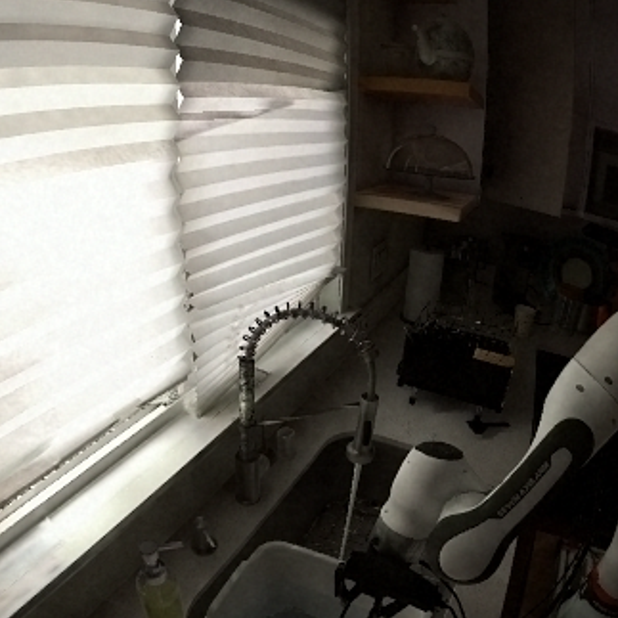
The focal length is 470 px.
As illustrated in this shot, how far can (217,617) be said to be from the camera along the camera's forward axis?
26.77 inches

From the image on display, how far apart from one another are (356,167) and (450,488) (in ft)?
3.348

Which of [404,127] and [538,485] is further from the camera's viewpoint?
[404,127]

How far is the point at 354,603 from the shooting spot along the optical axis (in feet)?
2.679

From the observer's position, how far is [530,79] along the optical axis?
62.22 inches

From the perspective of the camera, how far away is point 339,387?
1.360 metres

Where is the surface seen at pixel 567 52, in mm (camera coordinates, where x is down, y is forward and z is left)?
(-986, 1429, -983)

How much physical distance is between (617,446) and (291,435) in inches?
64.01

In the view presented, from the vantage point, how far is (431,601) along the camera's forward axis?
0.540 metres

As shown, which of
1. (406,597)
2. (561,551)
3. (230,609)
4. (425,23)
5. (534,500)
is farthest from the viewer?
(425,23)

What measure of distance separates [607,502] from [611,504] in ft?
0.081

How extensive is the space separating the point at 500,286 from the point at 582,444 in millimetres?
1738

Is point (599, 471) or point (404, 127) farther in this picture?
point (404, 127)

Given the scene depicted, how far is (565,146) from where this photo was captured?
155.6 cm

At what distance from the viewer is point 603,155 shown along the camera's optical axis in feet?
5.314

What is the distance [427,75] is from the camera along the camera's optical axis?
1205mm

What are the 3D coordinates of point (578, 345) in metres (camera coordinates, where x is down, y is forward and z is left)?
(0.116, 1.743, -1.125)
